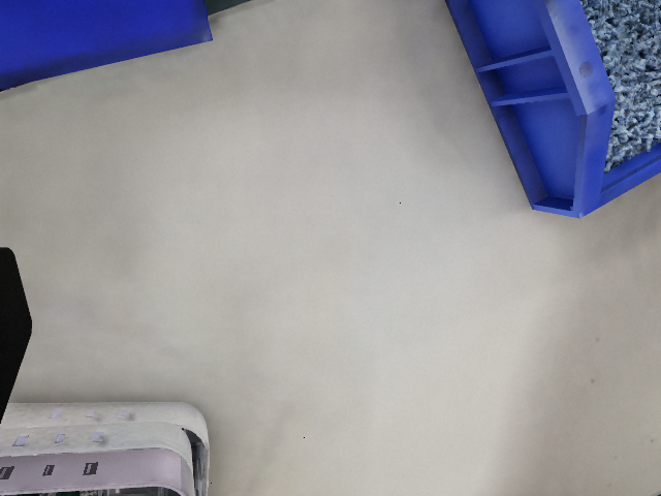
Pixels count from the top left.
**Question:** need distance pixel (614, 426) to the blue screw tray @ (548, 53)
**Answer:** 0.202 meters

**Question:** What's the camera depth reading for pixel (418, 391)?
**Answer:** 0.306 meters

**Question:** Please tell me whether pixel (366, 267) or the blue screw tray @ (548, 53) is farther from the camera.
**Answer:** pixel (366, 267)

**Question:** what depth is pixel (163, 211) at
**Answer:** 0.268 meters

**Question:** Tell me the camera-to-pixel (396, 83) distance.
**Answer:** 0.281 meters

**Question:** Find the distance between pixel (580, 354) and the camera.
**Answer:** 0.323 meters

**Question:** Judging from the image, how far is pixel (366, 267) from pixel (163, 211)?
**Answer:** 0.090 meters

